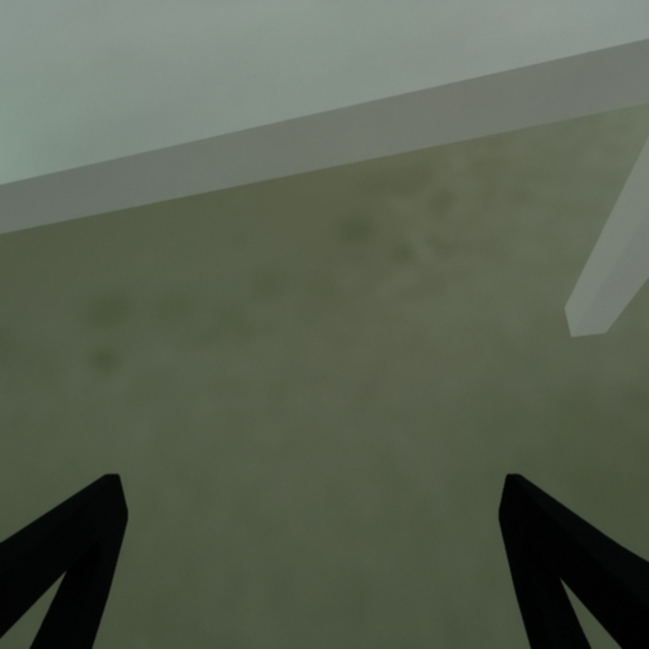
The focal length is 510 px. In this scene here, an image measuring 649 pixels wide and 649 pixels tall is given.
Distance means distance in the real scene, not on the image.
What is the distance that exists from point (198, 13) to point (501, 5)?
0.131 m

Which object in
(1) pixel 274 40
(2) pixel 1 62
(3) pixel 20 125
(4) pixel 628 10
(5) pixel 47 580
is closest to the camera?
(5) pixel 47 580

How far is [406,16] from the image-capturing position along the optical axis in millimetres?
200

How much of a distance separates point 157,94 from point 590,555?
0.224 metres

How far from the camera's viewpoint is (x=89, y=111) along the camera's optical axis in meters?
0.227

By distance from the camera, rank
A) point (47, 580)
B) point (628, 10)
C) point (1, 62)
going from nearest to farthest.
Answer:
point (47, 580), point (628, 10), point (1, 62)

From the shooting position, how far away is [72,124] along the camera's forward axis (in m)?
0.226

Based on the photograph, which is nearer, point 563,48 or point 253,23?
point 563,48

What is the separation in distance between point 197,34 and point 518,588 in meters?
0.240

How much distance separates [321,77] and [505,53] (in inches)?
2.67

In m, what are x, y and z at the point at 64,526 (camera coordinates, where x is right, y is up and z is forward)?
(-0.048, -0.037, 0.094)

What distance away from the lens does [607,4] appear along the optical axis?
0.179m

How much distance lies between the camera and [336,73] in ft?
0.653

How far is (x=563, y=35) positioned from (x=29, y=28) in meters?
0.251

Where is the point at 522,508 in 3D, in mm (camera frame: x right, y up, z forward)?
(42, -39, 108)

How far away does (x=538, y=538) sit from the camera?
101 mm

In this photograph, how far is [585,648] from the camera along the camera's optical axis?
0.097 metres

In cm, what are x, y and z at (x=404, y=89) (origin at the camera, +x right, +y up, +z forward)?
(2.9, 8.6, 18.8)

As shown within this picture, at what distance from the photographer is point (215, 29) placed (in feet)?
0.738

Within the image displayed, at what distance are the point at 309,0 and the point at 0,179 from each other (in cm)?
15.5

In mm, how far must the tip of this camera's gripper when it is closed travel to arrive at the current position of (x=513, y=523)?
46

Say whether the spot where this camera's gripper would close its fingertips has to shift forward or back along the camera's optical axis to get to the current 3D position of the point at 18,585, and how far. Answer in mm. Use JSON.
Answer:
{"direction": "back", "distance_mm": 40}

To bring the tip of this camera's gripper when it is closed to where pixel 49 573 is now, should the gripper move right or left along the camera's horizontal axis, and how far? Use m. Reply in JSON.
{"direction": "left", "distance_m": 0.045}

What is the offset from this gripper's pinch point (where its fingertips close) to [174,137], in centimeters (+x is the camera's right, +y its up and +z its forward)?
(-5.8, 11.6, 8.7)

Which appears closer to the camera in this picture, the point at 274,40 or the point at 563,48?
the point at 563,48

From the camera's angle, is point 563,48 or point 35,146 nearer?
point 563,48

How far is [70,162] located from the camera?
0.715 ft
